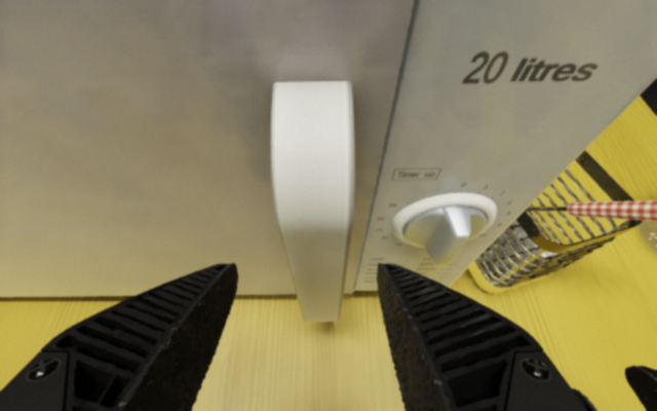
In this image, the depth of the checkered utensil is roughly 20 centimetres.
Aligning the TCP with the steel wire basket located at column 513, row 256 requires a shift to the right.
In the wrist camera view, aligning the jaws with the spot at column 462, row 232 takes a move of 7 centimetres to the right and 0 centimetres up.
Measured along the approach axis, the fingertips are short of the steel wire basket located at column 513, row 256 by 13 centimetres.
